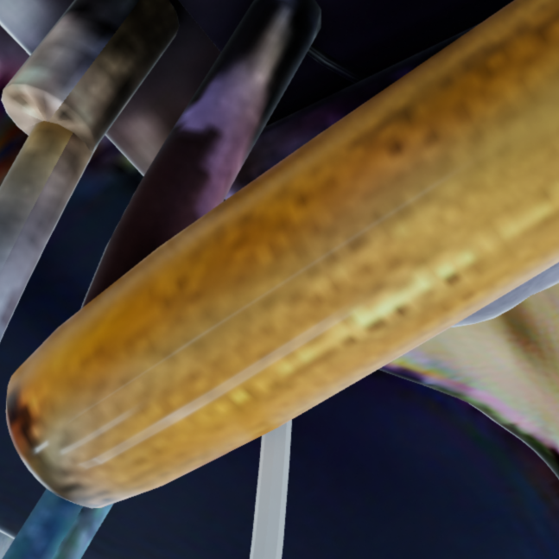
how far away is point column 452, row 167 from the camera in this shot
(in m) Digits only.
0.107
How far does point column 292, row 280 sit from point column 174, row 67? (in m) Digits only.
0.093
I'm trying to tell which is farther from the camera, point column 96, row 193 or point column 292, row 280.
point column 96, row 193
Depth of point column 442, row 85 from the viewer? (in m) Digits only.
0.109
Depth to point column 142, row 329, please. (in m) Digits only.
0.118
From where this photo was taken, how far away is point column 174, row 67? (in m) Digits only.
0.195
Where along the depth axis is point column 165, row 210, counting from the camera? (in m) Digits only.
0.153
